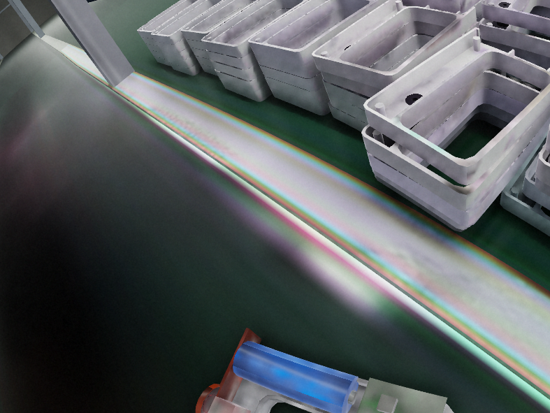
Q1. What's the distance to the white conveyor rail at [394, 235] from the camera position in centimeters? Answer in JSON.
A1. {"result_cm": 18.0}

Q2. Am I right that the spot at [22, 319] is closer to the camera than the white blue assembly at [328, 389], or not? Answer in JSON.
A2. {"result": false}

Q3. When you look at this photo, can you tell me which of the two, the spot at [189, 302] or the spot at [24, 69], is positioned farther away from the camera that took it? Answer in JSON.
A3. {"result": "spot at [24, 69]"}

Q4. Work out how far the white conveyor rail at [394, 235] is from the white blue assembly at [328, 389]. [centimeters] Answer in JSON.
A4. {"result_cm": 8.5}

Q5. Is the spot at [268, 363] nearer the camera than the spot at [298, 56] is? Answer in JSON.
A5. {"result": true}

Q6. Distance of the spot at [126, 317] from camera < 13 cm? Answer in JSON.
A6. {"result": false}

